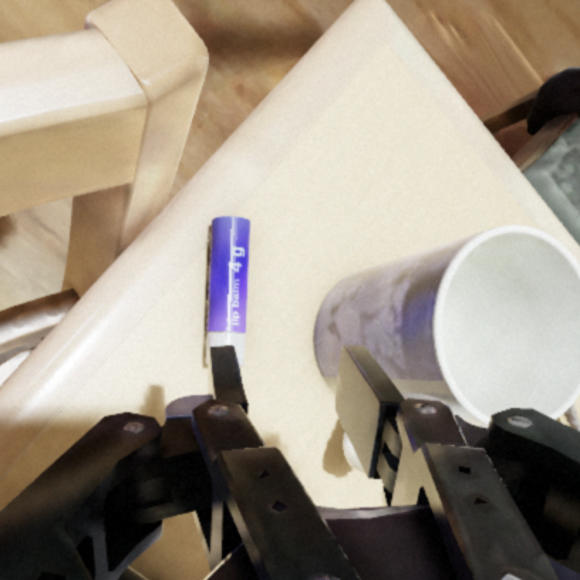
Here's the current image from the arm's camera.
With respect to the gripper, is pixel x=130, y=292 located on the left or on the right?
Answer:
left
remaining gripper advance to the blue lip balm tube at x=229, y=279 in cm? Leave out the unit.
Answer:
9.9
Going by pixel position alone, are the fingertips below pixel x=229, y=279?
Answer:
yes
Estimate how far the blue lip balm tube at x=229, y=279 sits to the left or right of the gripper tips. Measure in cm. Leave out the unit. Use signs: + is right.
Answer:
-0.8
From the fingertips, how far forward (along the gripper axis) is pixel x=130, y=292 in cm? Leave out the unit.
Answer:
10.3
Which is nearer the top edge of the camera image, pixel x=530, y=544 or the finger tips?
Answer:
the finger tips
